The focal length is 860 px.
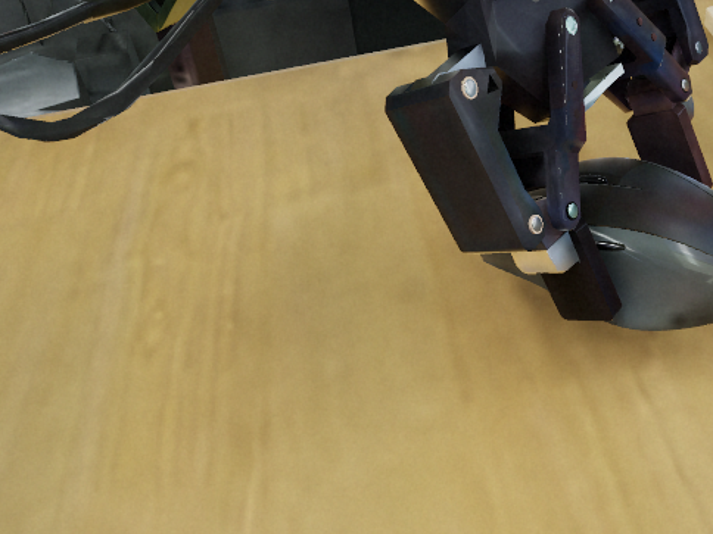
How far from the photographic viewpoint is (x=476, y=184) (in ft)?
0.829

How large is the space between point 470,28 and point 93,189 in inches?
11.41

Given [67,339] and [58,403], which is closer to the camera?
[58,403]

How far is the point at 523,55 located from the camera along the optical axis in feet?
0.866

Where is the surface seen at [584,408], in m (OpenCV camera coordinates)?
(0.084, 0.052, 0.318)

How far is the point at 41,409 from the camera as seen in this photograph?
36.1cm

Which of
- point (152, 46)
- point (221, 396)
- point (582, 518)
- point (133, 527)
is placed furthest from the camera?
point (152, 46)

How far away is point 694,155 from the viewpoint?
0.325 metres

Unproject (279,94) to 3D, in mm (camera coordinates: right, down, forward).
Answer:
(-48, -106, 531)

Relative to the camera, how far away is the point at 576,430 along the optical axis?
0.312 metres

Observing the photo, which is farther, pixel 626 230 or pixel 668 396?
pixel 668 396

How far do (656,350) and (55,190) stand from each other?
335 mm

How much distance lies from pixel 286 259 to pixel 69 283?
0.109 meters

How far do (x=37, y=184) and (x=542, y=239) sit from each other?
0.334 meters

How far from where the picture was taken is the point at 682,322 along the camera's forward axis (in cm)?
29.2

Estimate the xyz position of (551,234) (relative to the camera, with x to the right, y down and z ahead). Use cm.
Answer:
(6.2, -1.0, 27.4)

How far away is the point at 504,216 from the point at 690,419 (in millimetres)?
115

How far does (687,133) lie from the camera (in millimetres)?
322

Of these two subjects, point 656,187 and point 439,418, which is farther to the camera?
point 439,418

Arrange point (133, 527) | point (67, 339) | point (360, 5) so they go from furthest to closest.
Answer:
point (360, 5)
point (67, 339)
point (133, 527)

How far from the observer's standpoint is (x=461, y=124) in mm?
241

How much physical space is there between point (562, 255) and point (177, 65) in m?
1.578

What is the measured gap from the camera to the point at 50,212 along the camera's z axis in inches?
18.61
